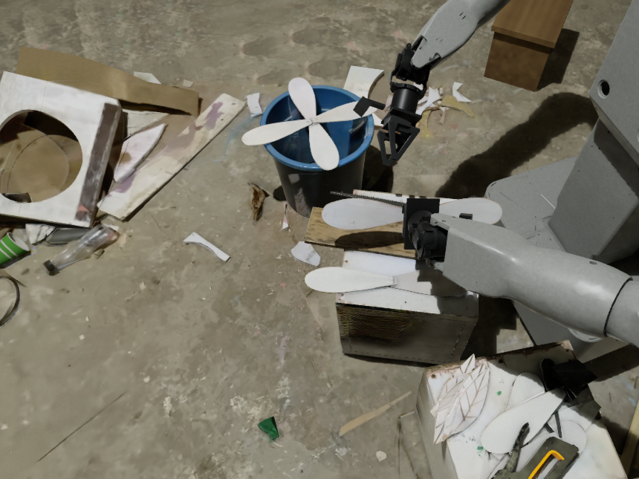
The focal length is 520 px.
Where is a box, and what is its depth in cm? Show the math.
Pixel: (429, 338)
Opposite edges: (338, 322), (474, 328)
Span in the image = sqrt((474 - 338)^2 + (328 - 322)^2) = 136 px
True span: about 31.3 cm
Depth = focal length * true span / span in the image = 520 * 31.3 / 136 = 119.7 cm
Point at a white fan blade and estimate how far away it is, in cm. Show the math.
Pixel: (362, 209)
Opposite edges: (362, 199), (362, 229)
Span in the image = 229 - 199 = 30 px
True span: about 6.5 cm
Depth = focal length * true span / span in the image = 520 * 6.5 / 30 = 112.7 cm
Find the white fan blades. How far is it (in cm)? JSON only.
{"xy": [305, 99], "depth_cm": 146.3}
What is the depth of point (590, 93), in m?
0.945
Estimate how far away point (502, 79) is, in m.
1.919
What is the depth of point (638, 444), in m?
1.281
